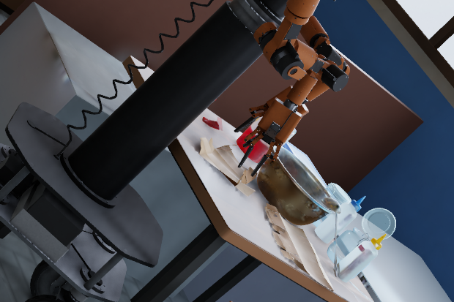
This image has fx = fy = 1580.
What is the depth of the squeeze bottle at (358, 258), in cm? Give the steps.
Physical size: about 12.8 cm
Edge pixels: (337, 277), (373, 245)
Size in the image = sqrt((373 - 337)^2 + (277 - 245)^2) = 48 px
Depth = focal length * physical size / size in the image = 1580 * 12.8 / 48 = 421.3 cm
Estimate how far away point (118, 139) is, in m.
3.935
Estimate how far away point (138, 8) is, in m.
4.936
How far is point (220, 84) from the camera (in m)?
3.908
